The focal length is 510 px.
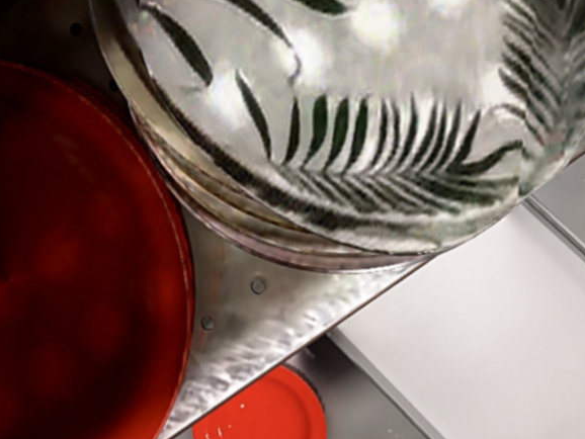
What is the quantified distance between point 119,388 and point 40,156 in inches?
5.47

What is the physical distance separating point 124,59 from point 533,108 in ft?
0.61

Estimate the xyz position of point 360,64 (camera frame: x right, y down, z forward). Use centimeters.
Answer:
(3.1, -7.1, 23.1)

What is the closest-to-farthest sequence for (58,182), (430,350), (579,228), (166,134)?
1. (166,134)
2. (58,182)
3. (579,228)
4. (430,350)

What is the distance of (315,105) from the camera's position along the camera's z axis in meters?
0.23

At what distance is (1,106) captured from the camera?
280mm

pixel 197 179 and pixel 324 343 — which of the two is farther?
pixel 324 343

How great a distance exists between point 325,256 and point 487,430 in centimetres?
60.5

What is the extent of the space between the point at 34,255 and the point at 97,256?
39 millimetres

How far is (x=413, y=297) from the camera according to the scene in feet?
2.41

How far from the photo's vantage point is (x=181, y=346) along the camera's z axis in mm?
260

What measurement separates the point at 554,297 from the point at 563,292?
1.4 cm

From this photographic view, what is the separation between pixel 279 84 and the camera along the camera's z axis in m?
0.24

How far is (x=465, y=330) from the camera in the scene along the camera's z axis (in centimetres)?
72.7

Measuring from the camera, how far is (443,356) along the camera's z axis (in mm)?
731

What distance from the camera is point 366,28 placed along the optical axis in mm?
230

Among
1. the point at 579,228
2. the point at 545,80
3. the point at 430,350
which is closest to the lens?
the point at 545,80

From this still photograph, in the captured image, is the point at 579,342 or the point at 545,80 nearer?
the point at 545,80

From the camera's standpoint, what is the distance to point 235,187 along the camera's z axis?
0.791 feet

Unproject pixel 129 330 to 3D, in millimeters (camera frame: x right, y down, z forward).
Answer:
(-90, 61, 278)

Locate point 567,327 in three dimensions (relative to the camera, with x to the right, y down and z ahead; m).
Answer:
(0.371, 0.145, 0.710)

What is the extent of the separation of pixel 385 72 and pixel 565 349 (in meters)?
0.63
